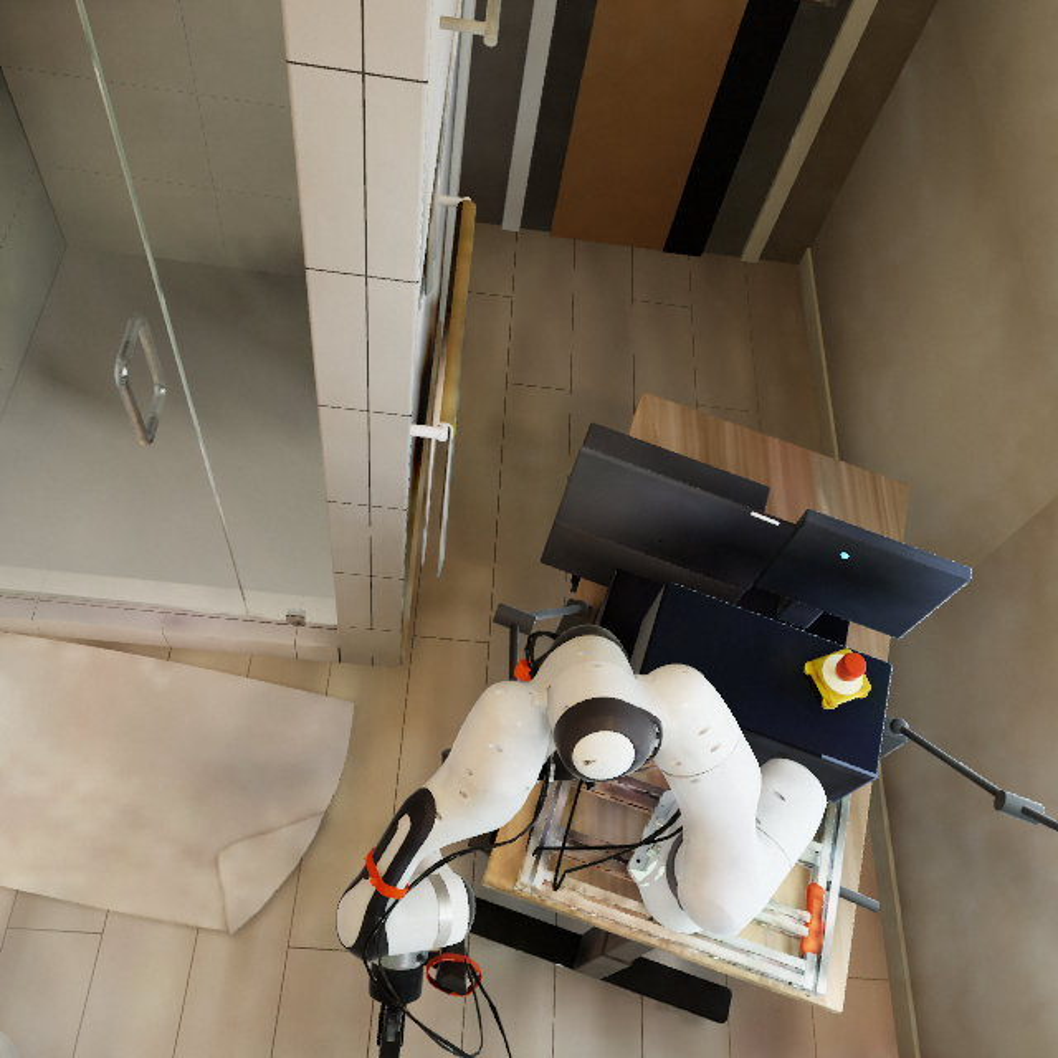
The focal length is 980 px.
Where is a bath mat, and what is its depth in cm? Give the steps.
Position in the image: (217, 804)
Edges: (128, 914), (179, 663)
Apparent span = sqrt((179 - 128)**2 + (914 - 663)**2) = 256 px
True span ~ 57.8 cm
Depth = focal length * true span / apparent span = 980 * 57.8 / 256 = 221.3 cm
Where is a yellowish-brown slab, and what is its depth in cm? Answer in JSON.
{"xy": [460, 285], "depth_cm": 167.9}
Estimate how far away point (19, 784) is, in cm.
223.8
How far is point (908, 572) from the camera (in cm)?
151.6
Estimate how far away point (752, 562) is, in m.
1.64
